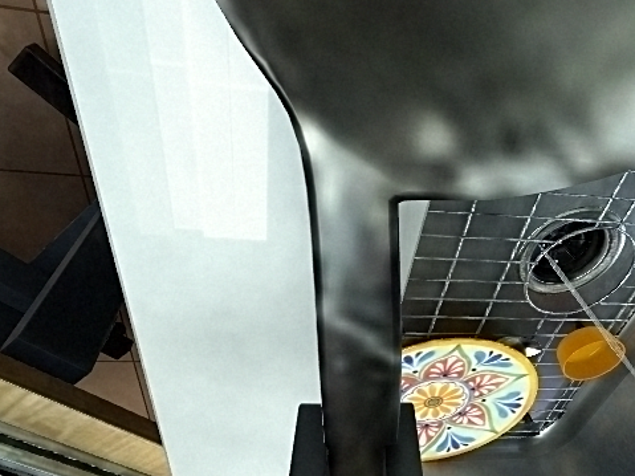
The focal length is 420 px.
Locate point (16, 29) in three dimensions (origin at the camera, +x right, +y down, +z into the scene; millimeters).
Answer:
(-574, -398, 930)

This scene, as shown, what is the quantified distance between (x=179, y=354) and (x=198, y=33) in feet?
0.341

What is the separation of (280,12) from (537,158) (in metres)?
0.032

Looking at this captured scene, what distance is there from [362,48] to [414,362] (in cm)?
47.1

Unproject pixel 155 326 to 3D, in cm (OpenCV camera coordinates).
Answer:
(-5.1, 3.0, 14.4)

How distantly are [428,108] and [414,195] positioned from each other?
0.010 m

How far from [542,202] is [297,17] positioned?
0.432 meters

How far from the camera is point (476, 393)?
0.522 meters

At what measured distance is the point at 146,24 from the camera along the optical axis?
95 mm

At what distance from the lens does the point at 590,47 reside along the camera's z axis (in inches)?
1.74

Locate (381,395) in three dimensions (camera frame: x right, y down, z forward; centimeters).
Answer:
(1.2, 2.9, 7.5)

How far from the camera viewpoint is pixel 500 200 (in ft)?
1.313

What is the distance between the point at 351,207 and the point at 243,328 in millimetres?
103

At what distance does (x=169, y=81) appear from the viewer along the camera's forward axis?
101 mm

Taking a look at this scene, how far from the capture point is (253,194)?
117 mm

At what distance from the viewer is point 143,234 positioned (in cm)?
12.4

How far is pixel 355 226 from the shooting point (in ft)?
0.180

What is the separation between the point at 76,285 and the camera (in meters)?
0.618
